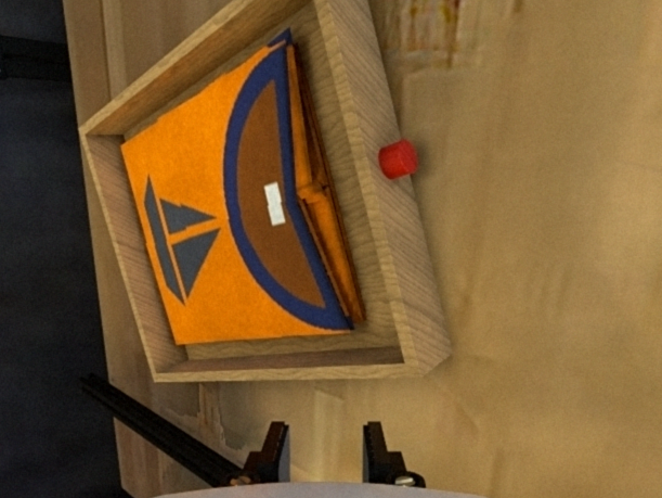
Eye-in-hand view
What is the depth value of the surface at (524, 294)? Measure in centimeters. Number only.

25.6

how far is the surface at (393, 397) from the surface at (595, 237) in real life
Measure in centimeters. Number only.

16.0

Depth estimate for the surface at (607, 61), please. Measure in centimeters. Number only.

21.8

